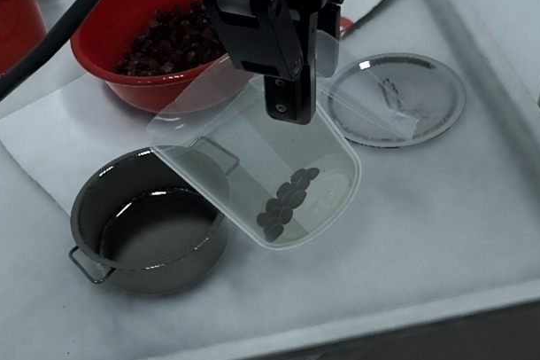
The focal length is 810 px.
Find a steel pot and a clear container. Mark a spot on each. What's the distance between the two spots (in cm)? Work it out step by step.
Steel pot: pixel (150, 235), depth ≈ 53.2 cm
Clear container: pixel (296, 171), depth ≈ 38.2 cm
Gap in the image plane ≈ 8.7 cm
Depth gap = 53.2 − 38.2 = 15.0 cm
Straight-line distance = √(gap in the image plane² + depth gap²) = √(8.7² + 15.0²) = 17.3 cm
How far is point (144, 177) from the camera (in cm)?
54.9
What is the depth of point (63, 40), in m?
0.243
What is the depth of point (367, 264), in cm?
48.0
